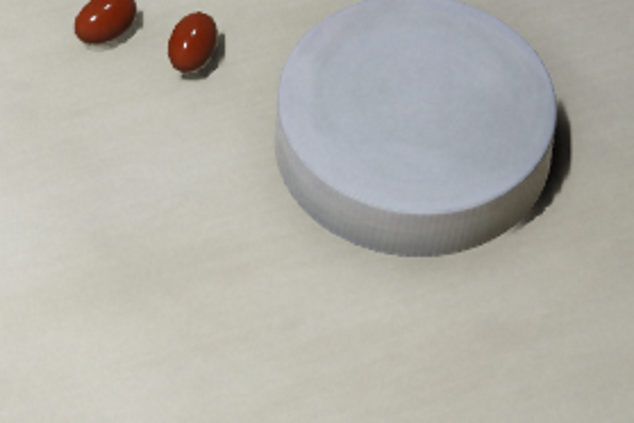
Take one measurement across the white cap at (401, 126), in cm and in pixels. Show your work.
True size ≈ 3.9 cm
Edges: (275, 126), (556, 126)
Size in the image = 556 - 275 = 281 px
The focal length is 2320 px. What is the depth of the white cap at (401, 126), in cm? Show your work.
Distance = focal length · true size / size in the image = 2320 · 3.9 / 281 = 32.2 cm
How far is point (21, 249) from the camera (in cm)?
31.8
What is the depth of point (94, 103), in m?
0.336
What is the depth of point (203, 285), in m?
0.316
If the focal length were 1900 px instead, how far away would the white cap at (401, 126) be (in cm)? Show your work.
Distance = focal length · true size / size in the image = 1900 · 3.9 / 281 = 26.4 cm
